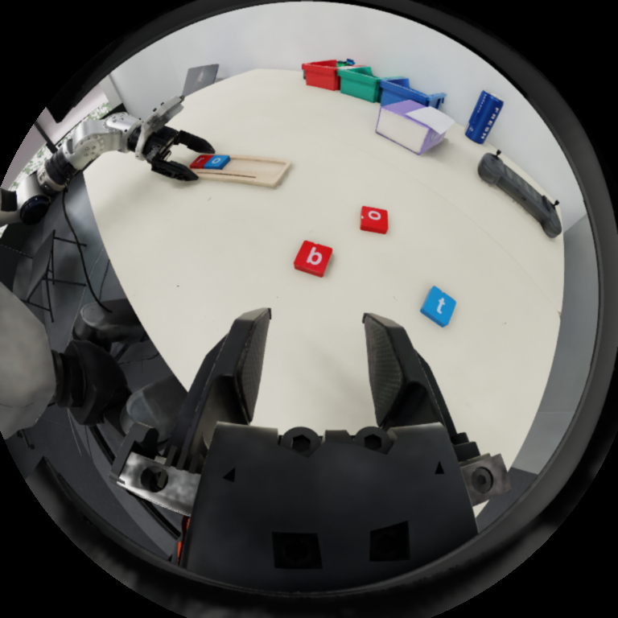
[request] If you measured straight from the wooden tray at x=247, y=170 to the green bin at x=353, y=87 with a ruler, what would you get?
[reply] 0.414m.
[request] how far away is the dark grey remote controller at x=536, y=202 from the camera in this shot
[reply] 0.239m.
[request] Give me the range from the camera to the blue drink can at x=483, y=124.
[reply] 0.287m.
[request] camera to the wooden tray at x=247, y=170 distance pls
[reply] 0.283m.
